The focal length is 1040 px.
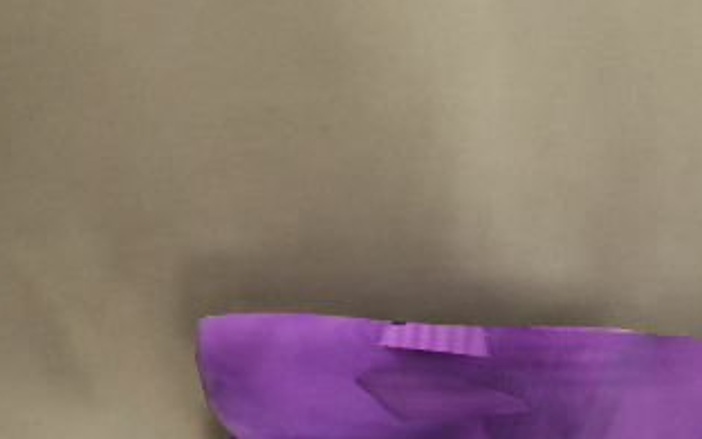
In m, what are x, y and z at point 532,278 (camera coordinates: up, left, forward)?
(-0.008, -0.024, 0.136)

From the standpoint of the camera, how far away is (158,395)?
15.2 cm

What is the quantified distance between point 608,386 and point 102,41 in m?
0.07

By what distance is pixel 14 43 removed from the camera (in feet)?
0.41

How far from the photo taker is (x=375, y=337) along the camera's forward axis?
12.8 centimetres

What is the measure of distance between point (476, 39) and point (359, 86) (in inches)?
0.58

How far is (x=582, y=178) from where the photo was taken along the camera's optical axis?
0.13 metres

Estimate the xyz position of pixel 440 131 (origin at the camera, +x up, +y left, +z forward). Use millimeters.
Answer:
(11, -11, 126)

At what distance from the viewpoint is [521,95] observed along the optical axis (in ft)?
0.40

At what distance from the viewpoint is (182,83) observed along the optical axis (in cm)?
12.6

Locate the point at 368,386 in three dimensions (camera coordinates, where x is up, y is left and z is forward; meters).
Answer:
(-0.021, -0.002, 0.127)

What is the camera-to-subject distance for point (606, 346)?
0.398ft

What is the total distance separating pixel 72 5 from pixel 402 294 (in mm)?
53

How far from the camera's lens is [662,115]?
122mm

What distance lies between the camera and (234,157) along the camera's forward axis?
13.1cm
